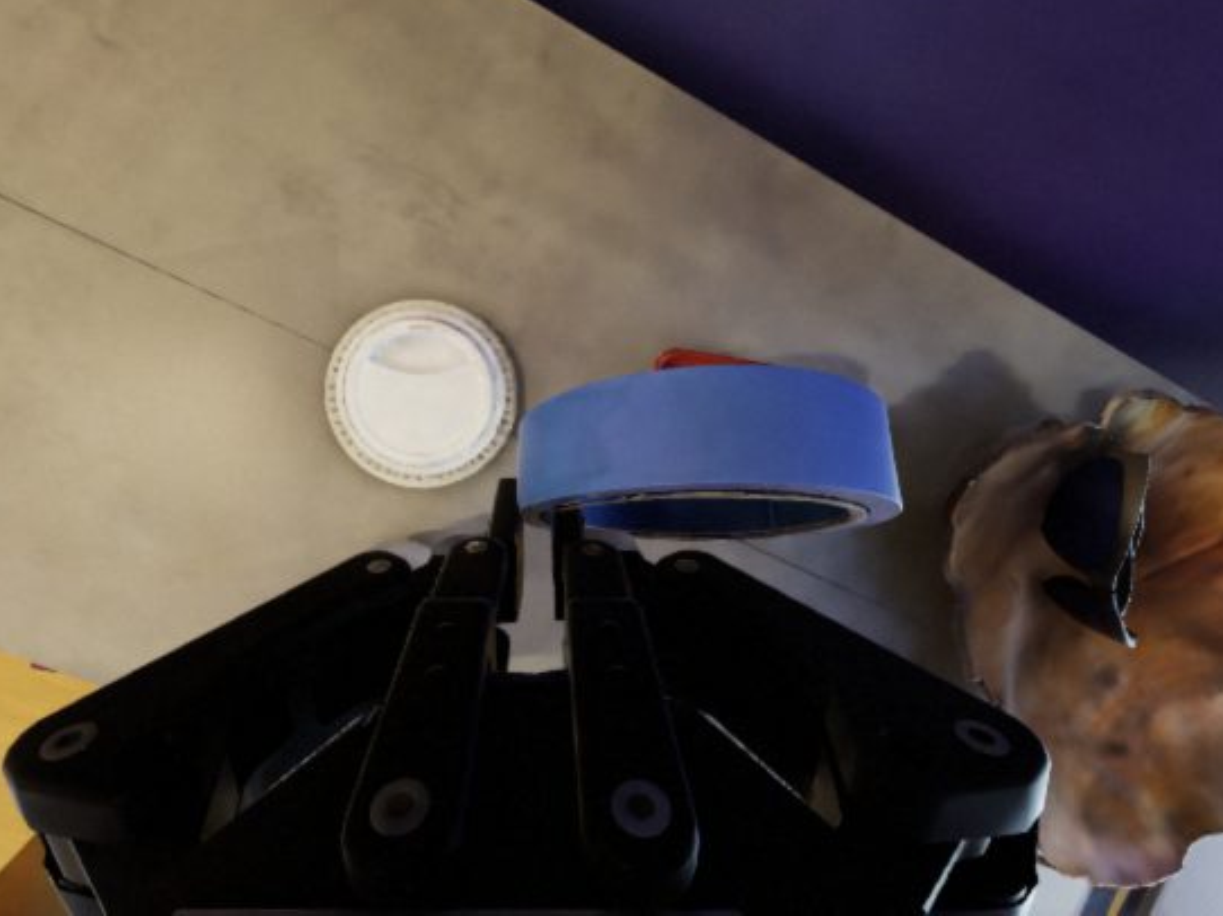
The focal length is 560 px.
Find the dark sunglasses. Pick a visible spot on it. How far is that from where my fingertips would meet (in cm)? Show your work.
Where the fingertips would meet: pixel (539, 511), depth ~ 15.9 cm
Dark sunglasses: pixel (1095, 529), depth ~ 31.4 cm
Ahead = object depth - fingertip depth = 31.4 - 15.9 = 15.5 cm
Right of the fingertips ~ 31.1 cm
Down from the fingertips ~ 3.4 cm
Straight-line distance = sqrt(ahead**2 + right**2 + down**2) = sqrt(15.5**2 + 31.1**2 + 3.4**2) = 34.9 cm
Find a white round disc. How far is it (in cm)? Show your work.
Location: (350, 447)
Edges: (324, 393), (516, 393)
Apparent size = 516 - 324 = 192 px
Physical size ~ 10.3 cm
Depth = focal length * physical size / apparent size = 560 * 10.3 / 192 = 30.0 cm
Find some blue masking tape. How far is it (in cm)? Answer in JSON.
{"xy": [759, 423], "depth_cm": 10.6}
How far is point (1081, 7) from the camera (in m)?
0.219
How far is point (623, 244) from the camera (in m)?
0.322
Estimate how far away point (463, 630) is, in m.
0.083
